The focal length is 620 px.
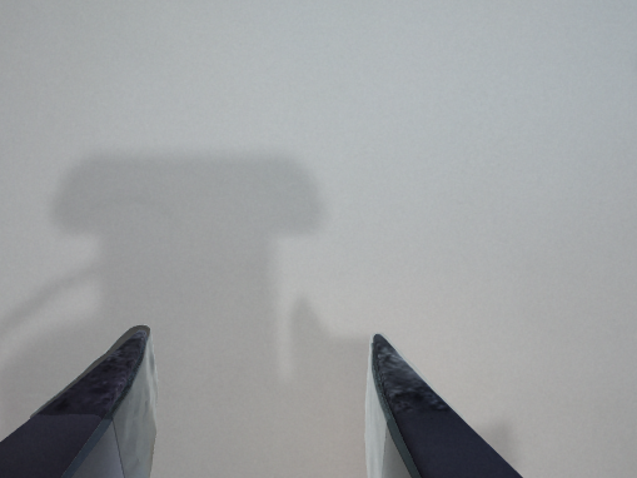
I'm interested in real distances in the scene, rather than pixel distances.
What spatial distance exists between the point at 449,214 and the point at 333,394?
0.070 m

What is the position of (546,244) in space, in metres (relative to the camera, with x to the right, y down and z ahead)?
(0.075, 0.002, 0.208)

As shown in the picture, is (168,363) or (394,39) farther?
(394,39)

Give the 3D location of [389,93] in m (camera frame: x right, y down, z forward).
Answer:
(0.024, -0.050, 0.216)

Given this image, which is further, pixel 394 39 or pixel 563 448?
pixel 394 39

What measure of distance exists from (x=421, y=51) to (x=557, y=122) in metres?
0.052

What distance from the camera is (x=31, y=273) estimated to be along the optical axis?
20.1 centimetres

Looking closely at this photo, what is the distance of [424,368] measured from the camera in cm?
19.9

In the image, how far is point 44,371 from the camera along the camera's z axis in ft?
0.641

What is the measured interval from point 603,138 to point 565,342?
7.1cm

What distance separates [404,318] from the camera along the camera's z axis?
0.663 ft

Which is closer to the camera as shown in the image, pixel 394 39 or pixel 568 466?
pixel 568 466

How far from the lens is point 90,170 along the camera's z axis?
0.681 feet

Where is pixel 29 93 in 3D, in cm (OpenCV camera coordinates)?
(-9.9, -5.0, 21.2)

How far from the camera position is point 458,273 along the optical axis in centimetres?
20.5

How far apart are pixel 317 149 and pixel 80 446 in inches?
6.08

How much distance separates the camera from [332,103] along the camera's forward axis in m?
0.214

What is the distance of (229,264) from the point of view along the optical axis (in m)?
0.203

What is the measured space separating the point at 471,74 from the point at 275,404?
0.129 metres

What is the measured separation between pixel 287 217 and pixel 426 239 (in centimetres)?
4.6

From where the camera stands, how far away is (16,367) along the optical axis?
0.195 metres
